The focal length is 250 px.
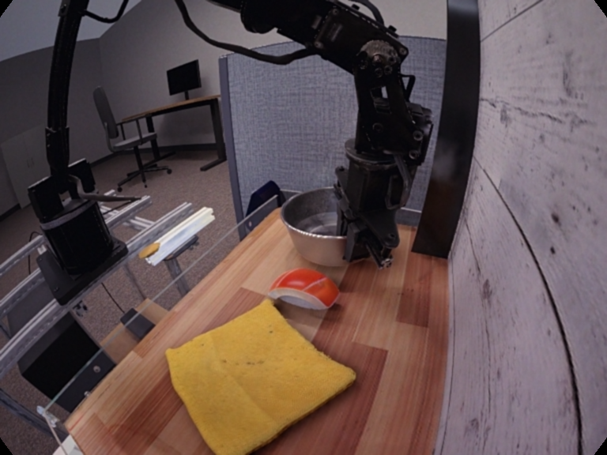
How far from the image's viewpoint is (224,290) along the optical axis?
0.239m

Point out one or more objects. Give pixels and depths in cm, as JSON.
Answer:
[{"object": "yellow cloth", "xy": [247, 364], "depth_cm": 15.9}]

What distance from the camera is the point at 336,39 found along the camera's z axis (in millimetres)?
108

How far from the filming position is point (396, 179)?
0.172 m

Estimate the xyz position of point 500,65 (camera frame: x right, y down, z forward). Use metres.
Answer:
(0.125, -0.103, 0.103)

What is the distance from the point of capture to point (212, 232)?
4.450 feet

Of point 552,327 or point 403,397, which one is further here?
point 403,397

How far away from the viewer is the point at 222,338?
17.7 centimetres

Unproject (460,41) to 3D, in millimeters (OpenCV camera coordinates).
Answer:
(134, -159, 147)

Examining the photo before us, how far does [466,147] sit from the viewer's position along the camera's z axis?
0.191 meters

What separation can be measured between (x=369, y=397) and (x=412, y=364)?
0.042 m

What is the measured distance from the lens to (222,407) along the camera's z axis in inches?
5.08

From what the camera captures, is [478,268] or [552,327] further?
[478,268]

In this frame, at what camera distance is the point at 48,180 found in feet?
0.630

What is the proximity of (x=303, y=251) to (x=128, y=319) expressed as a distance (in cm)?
63.5

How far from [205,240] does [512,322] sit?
1361mm

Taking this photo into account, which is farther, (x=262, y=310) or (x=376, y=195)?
(x=262, y=310)

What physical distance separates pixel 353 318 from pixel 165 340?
165mm
